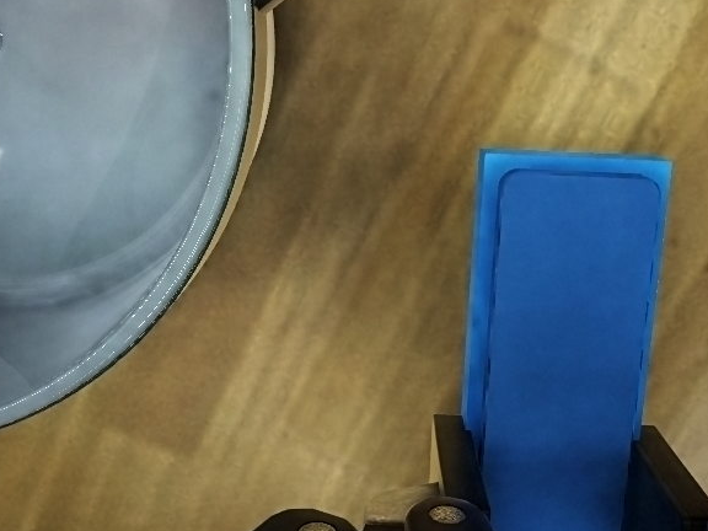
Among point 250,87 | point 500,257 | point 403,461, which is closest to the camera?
point 250,87

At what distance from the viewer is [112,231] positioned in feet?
0.59

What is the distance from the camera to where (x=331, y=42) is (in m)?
0.17

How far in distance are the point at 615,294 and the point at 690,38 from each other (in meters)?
0.06

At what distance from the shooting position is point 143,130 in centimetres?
17.5

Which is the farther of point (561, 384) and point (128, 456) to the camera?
point (128, 456)

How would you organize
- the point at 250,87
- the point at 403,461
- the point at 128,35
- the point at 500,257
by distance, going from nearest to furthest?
the point at 250,87 → the point at 500,257 → the point at 128,35 → the point at 403,461

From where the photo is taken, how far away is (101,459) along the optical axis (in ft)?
0.64

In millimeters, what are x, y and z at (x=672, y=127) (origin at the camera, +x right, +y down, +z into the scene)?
(65, -28, 174)

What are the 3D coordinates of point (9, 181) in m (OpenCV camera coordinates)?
(-0.071, -0.017, 0.178)

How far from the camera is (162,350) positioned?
0.19 meters

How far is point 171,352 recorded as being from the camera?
189mm

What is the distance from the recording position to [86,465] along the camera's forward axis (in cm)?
19.6

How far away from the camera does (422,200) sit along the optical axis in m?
0.18

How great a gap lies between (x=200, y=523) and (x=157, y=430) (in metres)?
0.02

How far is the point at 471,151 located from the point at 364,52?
0.098 ft

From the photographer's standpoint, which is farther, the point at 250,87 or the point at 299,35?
the point at 299,35

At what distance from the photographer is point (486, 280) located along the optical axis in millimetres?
151

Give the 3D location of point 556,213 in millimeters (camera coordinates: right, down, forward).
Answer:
(34, -9, 143)

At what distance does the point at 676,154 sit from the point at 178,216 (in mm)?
103

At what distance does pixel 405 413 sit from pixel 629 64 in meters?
0.09

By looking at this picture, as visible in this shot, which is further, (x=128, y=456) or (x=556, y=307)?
(x=128, y=456)

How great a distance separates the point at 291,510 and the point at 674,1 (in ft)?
0.40
